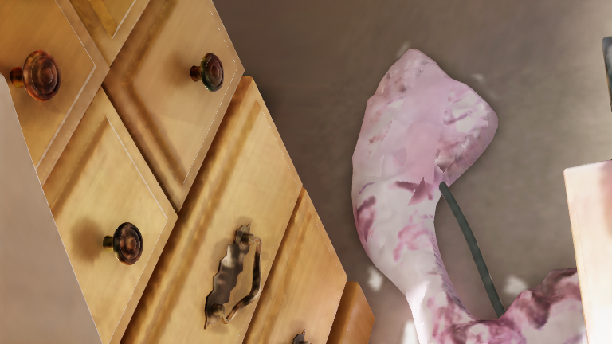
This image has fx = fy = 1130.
lens-to-spot at pixel (12, 220) distance:
44.7 centimeters
true distance the spot at pixel (194, 55) to the spot at pixel (280, 294):
25.7 centimeters
closer to camera (the spot at pixel (100, 160) vs the spot at pixel (232, 266)):
the spot at pixel (100, 160)
